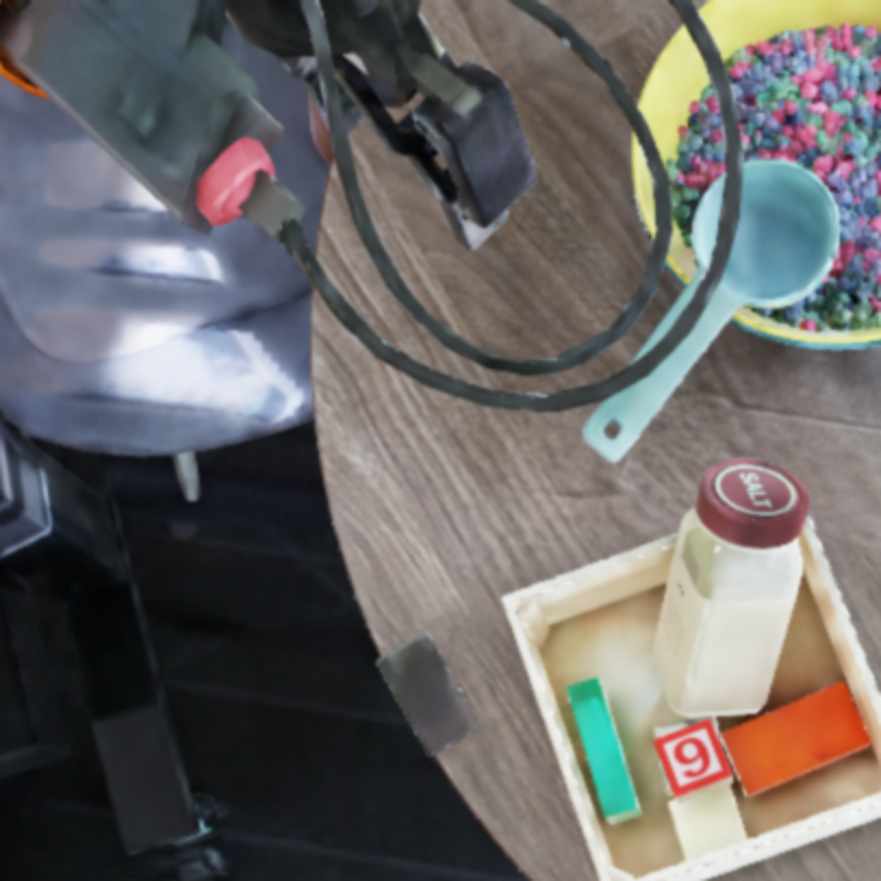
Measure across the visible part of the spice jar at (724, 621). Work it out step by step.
Real size ≈ 5.4 cm
Edge pixels: (661, 605), (784, 637)
Size in the image = √((784 − 661)² + (637 − 605)²) = 127 px
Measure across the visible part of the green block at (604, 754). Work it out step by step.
Real size ≈ 6.1 cm
Edge pixels: (582, 681), (624, 820)
Size in the image = √((624 − 582)² + (820 − 681)²) = 145 px
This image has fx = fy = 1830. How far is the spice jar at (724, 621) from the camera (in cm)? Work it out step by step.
Depth = focal length × real size ÷ size in the image = 1830 × 5.4 ÷ 127 = 77.8 cm
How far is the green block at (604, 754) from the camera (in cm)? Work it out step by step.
Depth = focal length × real size ÷ size in the image = 1830 × 6.1 ÷ 145 = 77.0 cm
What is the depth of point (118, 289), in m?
1.566
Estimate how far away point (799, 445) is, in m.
0.819
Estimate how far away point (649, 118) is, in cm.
78.5
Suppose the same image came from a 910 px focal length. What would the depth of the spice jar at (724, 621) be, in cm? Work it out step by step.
Depth = focal length × real size ÷ size in the image = 910 × 5.4 ÷ 127 = 38.7 cm
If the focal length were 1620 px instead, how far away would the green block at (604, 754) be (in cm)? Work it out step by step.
Depth = focal length × real size ÷ size in the image = 1620 × 6.1 ÷ 145 = 68.2 cm
